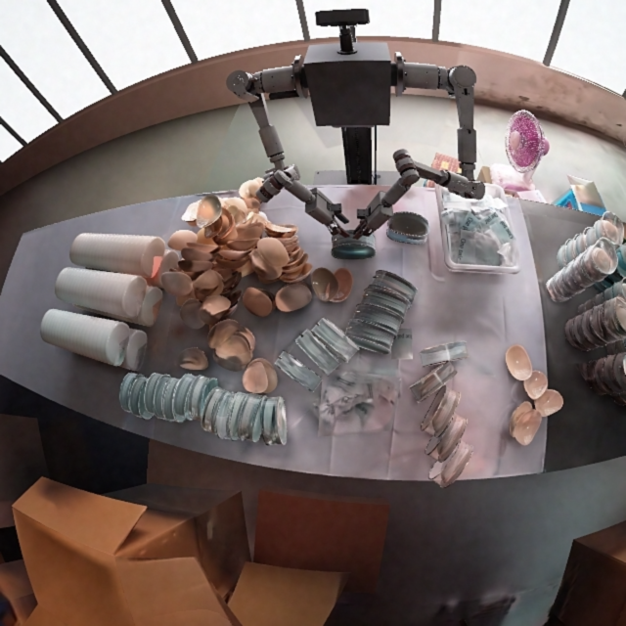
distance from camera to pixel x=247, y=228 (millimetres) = 1062
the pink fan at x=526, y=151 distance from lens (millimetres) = 1084
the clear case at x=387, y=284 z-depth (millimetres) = 972
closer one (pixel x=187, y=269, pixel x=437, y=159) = pixel x=187, y=269
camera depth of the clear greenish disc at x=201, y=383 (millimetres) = 973
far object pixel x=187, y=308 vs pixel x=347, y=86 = pixel x=187, y=308
